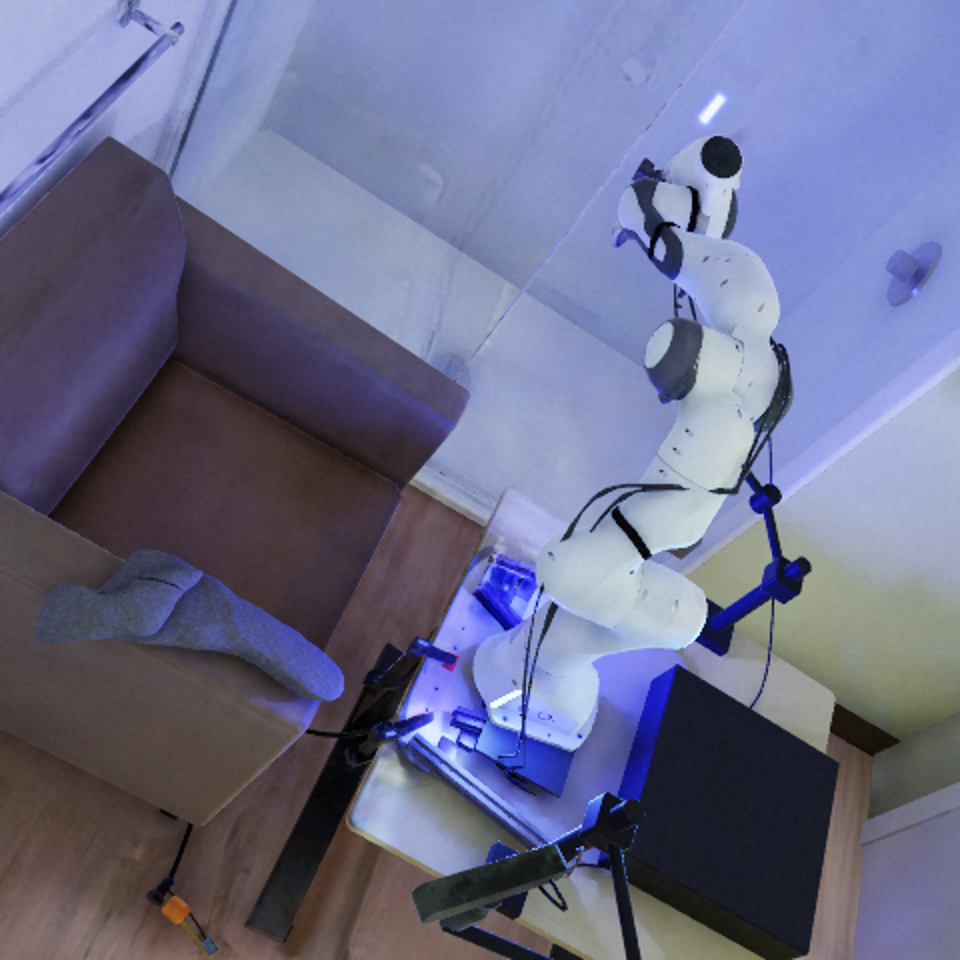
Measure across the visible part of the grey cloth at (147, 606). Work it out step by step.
True size ≈ 36.1 cm
Endpoints: (56, 587), (307, 640)
Apparent size = √((307 − 56)² + (640 − 587)²) = 257 px
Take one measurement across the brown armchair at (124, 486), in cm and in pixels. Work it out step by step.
True size ≈ 94.3 cm
Endpoints: (3, 729), (247, 243)
Apparent size = √((247 − 3)² + (729 − 243)²) = 544 px
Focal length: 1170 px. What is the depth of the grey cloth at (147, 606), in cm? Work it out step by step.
Depth = focal length × true size ÷ apparent size = 1170 × 36.1 ÷ 257 = 164.3 cm
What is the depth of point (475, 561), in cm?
197.6
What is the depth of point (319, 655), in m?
1.76
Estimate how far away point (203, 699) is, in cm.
175.2
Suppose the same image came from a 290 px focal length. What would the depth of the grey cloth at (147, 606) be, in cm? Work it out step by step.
Depth = focal length × true size ÷ apparent size = 290 × 36.1 ÷ 257 = 40.7 cm
